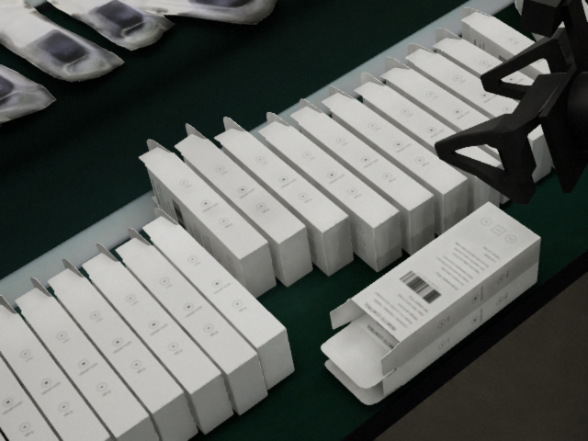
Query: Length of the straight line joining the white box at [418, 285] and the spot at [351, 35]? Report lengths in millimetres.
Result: 462 mm
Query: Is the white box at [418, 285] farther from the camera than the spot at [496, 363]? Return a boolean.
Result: false
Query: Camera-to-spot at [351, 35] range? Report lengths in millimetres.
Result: 1150 mm
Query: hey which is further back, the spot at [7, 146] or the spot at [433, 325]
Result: the spot at [7, 146]
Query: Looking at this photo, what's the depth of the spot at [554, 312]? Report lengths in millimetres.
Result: 1737 mm
